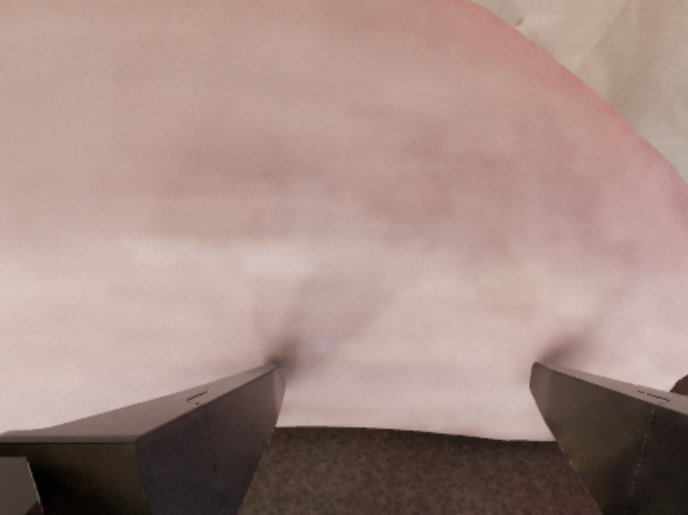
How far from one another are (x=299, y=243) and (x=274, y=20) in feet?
0.263

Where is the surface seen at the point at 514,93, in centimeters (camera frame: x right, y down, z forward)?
(5.8, -5.5, 14.0)

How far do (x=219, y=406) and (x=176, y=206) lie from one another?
5.6 cm

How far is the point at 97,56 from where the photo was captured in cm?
12.7

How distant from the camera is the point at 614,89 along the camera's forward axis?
1.315 ft

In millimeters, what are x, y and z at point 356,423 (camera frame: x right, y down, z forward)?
(6, 69, 165)

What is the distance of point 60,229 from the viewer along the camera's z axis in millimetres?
114

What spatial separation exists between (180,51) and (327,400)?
0.122 meters

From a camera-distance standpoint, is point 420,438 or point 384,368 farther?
point 420,438

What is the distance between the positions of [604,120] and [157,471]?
0.553 feet

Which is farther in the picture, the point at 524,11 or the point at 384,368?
the point at 524,11

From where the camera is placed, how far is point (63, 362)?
125 mm

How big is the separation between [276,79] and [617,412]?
0.419 feet

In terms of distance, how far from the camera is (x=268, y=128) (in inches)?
4.81

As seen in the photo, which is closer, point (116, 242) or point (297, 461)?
point (116, 242)

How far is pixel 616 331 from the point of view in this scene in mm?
127

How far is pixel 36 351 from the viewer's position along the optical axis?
122 millimetres

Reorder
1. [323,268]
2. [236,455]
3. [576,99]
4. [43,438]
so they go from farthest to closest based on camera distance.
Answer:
[576,99]
[323,268]
[236,455]
[43,438]

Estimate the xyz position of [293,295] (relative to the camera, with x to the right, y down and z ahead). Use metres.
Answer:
(-0.014, 0.012, 0.121)

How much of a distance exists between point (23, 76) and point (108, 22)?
1.19 inches

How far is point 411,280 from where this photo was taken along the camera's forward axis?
12.2 centimetres

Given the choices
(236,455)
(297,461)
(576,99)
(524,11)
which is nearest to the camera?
(236,455)

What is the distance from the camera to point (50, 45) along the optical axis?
0.128m
